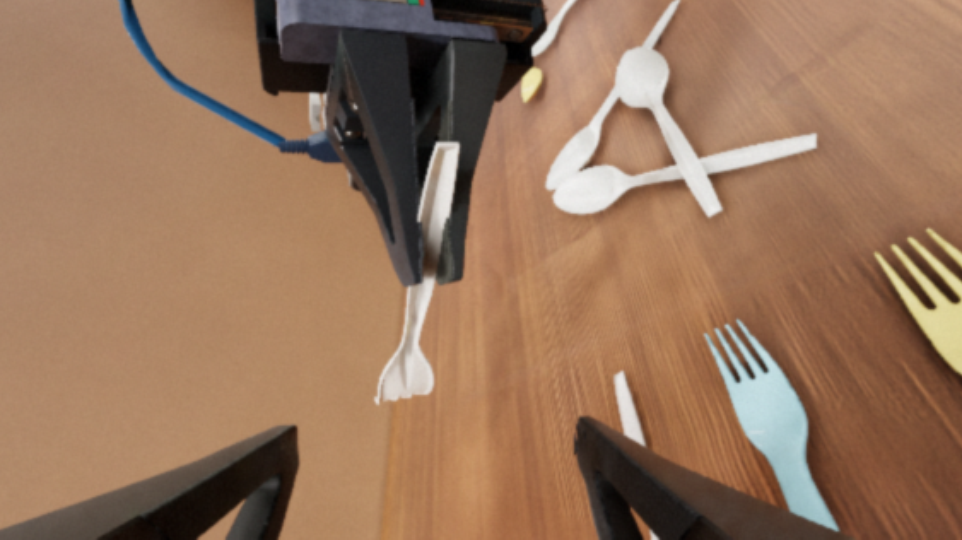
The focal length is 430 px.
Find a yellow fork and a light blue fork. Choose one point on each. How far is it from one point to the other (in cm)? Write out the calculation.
Yellow fork: at (949, 328), depth: about 14.3 cm
Light blue fork: at (780, 409), depth: about 17.6 cm
Gap across the image: about 5.1 cm
Depth gap = 17.6 - 14.3 = 3.3 cm
Distance = sqrt(gap across the image^2 + depth gap^2) = sqrt(5.1^2 + 3.3^2) = 6.1 cm
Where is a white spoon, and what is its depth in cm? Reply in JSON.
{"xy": [641, 76], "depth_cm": 32.2}
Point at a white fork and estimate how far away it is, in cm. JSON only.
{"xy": [404, 369], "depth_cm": 20.2}
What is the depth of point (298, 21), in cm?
12.2
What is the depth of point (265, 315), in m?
0.477
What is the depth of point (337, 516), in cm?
41.0
